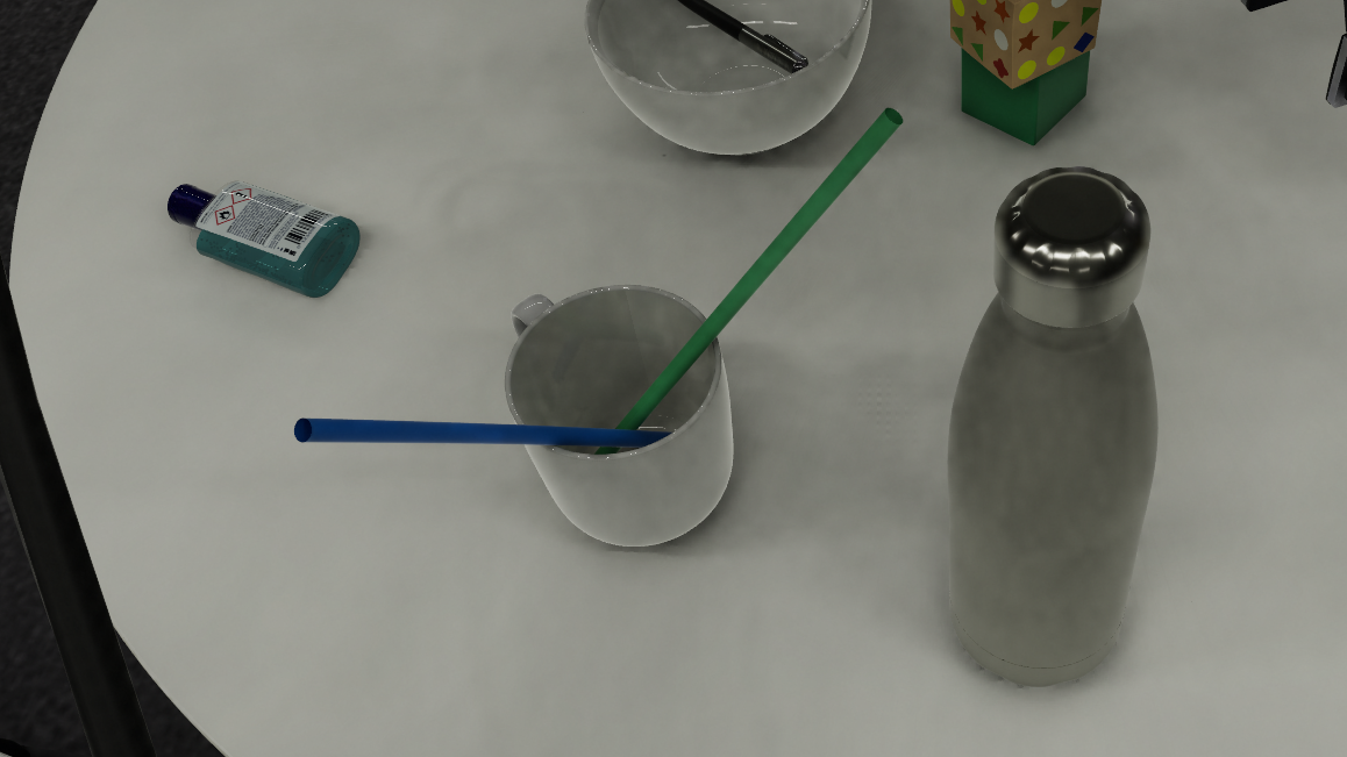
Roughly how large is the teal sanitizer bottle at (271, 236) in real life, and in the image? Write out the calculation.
Real size ~ 9.0 cm
Edge pixels: (201, 210), (348, 265)
Size in the image = sqrt((348 - 201)**2 + (265 - 210)**2) = 157 px
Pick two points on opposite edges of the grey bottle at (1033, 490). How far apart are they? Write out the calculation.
Real size ~ 6.7 cm
Edge pixels: (948, 484), (1149, 500)
Size in the image = sqrt((1149 - 948)**2 + (500 - 484)**2) = 202 px
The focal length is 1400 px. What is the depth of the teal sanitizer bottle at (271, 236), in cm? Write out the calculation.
Depth = focal length * real size / size in the image = 1400 * 9.0 / 157 = 80.3 cm
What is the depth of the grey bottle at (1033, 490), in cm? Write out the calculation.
Depth = focal length * real size / size in the image = 1400 * 6.7 / 202 = 46.4 cm
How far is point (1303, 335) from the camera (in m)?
0.654
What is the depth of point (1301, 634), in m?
0.569
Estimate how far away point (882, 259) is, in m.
0.721
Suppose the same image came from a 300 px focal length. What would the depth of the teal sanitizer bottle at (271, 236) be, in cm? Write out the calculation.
Depth = focal length * real size / size in the image = 300 * 9.0 / 157 = 17.2 cm
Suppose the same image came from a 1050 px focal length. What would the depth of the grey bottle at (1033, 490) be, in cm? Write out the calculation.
Depth = focal length * real size / size in the image = 1050 * 6.7 / 202 = 34.8 cm
